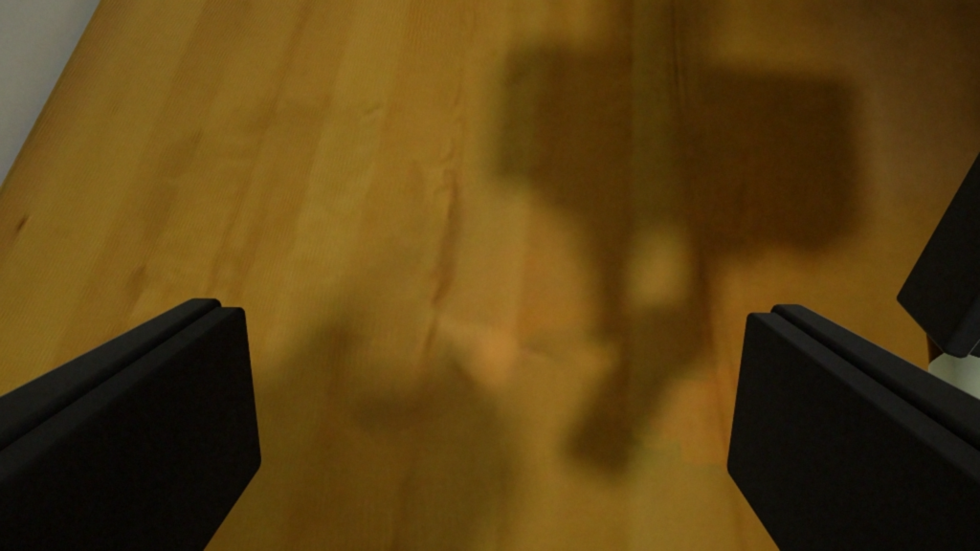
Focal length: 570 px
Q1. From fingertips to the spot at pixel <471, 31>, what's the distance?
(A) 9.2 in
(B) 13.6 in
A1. B

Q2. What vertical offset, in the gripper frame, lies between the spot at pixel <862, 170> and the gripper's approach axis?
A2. 0.5 in up

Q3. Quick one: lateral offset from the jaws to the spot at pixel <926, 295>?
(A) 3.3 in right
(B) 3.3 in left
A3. A

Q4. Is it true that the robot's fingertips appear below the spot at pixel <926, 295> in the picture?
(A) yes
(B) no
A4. A

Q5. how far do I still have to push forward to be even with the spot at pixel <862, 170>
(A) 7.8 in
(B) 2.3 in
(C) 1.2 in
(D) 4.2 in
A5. A

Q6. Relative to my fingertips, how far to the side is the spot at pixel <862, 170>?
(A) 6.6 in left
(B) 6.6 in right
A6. B

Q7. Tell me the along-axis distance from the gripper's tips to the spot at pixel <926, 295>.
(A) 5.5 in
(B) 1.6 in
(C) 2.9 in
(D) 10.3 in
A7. B

